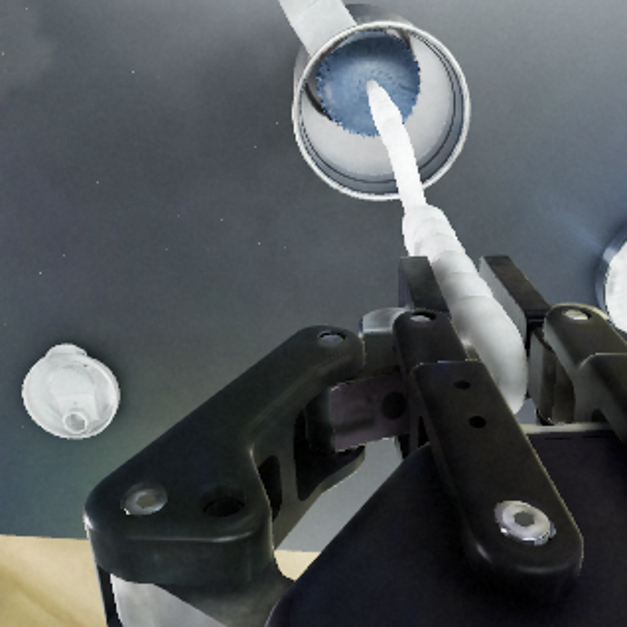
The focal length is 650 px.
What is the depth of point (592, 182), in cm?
55.5
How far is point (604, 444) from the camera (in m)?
0.09
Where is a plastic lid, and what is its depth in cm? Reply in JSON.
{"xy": [64, 375], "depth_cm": 60.5}
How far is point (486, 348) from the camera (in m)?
0.13
